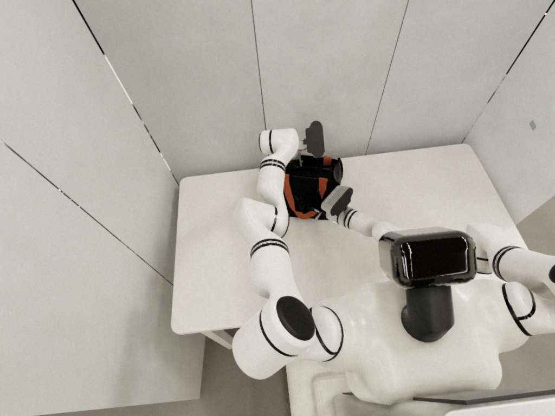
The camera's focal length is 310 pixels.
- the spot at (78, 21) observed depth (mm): 727
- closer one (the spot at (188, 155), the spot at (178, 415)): spot at (188, 155)
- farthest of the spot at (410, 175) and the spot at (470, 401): spot at (410, 175)
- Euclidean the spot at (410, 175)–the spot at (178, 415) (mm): 1512
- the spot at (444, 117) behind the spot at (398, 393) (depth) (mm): 734
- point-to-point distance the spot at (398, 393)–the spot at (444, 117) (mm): 1057
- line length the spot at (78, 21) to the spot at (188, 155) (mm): 536
